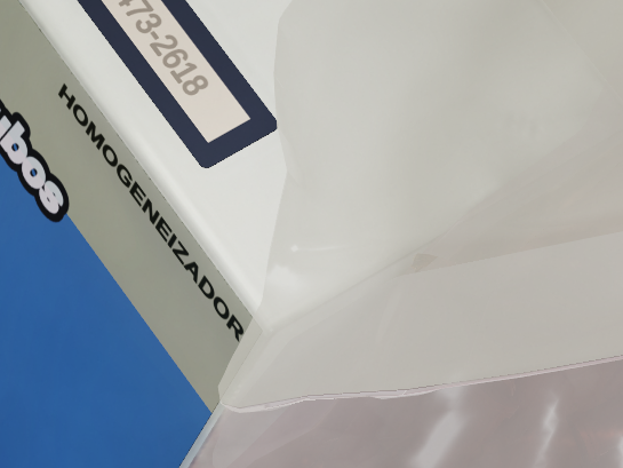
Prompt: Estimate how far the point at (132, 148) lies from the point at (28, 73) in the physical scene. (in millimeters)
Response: 38 mm

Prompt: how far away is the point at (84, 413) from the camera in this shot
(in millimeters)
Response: 1062 mm

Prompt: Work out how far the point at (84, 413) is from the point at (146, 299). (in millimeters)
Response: 42 mm

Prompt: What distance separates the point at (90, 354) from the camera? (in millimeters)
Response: 1055 mm

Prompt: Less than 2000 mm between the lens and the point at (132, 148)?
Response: Yes

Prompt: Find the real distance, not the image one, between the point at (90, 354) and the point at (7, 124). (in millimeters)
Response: 58 mm

